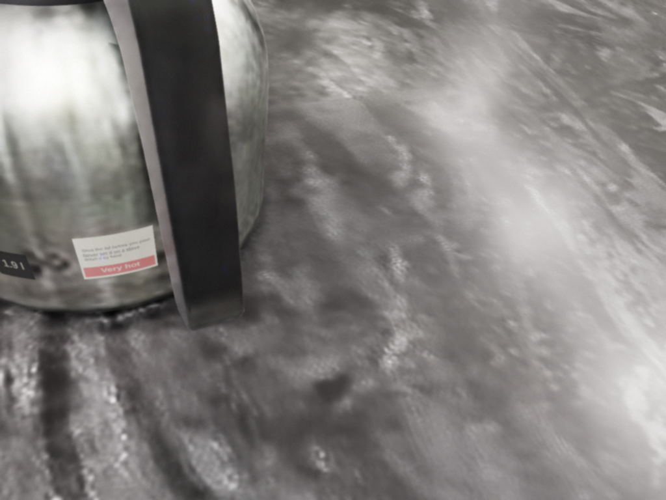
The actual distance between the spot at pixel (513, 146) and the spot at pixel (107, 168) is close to 26.5 centimetres.
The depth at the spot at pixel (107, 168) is 21.2 centimetres.
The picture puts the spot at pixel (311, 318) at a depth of 28.0 centimetres.
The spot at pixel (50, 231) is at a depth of 22.5 centimetres.
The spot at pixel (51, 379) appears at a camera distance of 24.6 centimetres.
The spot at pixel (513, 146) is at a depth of 39.1 centimetres.
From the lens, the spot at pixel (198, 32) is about 15.1 centimetres away.
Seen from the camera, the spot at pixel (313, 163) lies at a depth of 35.9 centimetres.
